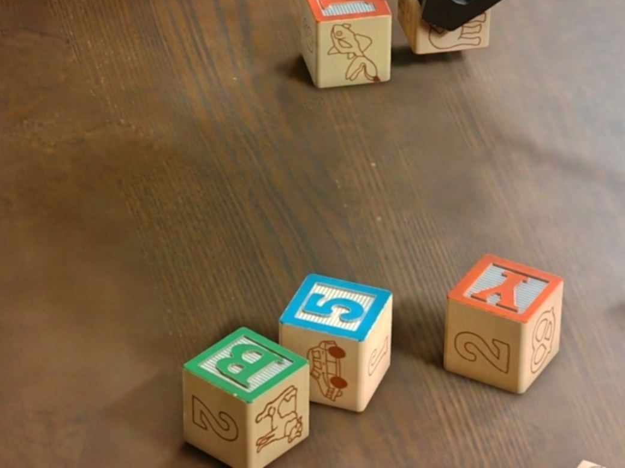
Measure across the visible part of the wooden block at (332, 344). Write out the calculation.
Physical size ≈ 4.1 cm
Opposite edges: (320, 403), (347, 281)
Size in pixels = √((347 − 320)² + (403 − 281)²) = 125 px
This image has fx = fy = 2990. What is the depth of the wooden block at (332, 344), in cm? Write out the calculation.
Depth = focal length × physical size / size in pixels = 2990 × 4.1 / 125 = 98.1 cm
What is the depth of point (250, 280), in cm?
104.3
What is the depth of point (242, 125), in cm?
112.7
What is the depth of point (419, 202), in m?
1.08
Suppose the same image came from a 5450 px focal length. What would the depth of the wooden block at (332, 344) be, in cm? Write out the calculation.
Depth = focal length × physical size / size in pixels = 5450 × 4.1 / 125 = 178.8 cm
